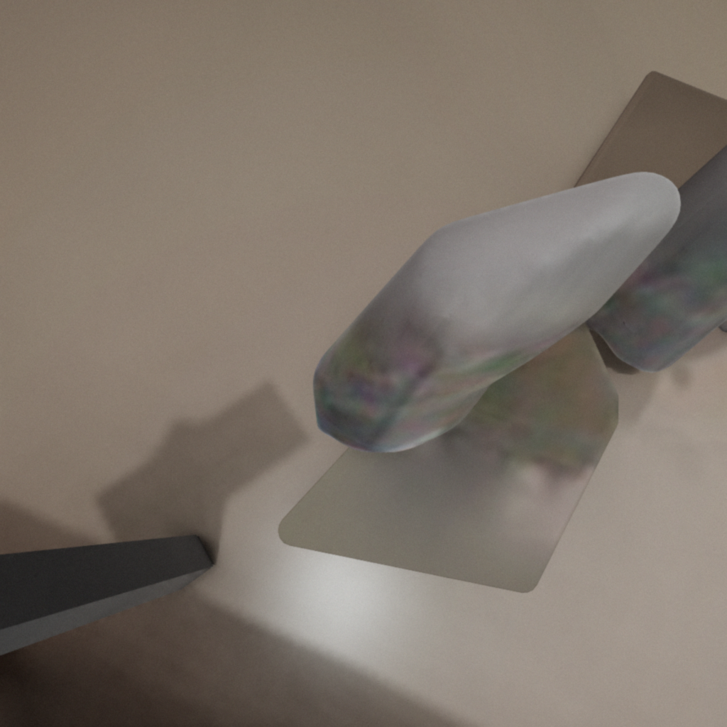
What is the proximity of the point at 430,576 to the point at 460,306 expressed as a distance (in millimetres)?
366

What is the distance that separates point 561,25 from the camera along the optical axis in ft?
2.530

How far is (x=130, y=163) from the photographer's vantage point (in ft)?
2.334

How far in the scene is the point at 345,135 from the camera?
715mm

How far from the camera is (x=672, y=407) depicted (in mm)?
569

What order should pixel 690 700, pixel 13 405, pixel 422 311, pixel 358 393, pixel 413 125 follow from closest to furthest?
pixel 422 311, pixel 358 393, pixel 690 700, pixel 13 405, pixel 413 125

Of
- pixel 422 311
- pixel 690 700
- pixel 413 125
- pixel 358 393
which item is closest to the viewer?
pixel 422 311

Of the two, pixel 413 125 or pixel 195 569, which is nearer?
pixel 195 569

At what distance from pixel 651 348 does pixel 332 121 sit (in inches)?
22.34

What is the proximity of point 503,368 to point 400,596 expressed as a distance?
1.077ft

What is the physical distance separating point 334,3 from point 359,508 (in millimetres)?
858

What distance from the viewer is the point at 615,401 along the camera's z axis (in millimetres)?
484

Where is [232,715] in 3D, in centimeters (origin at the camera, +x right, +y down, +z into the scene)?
(-14.0, 37.5, 48.4)

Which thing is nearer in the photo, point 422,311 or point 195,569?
point 422,311

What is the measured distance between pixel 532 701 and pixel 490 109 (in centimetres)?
79.8

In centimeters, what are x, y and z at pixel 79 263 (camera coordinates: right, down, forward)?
(-41.2, -14.6, 66.0)

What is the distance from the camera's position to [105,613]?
364mm

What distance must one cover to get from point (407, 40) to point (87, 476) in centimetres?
83.4

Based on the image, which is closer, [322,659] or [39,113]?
[322,659]

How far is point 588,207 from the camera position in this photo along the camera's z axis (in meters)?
0.243

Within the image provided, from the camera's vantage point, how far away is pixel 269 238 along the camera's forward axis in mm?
662

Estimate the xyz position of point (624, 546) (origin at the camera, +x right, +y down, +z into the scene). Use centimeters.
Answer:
(30.0, 21.0, 52.2)

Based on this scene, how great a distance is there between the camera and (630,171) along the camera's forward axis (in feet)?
1.917
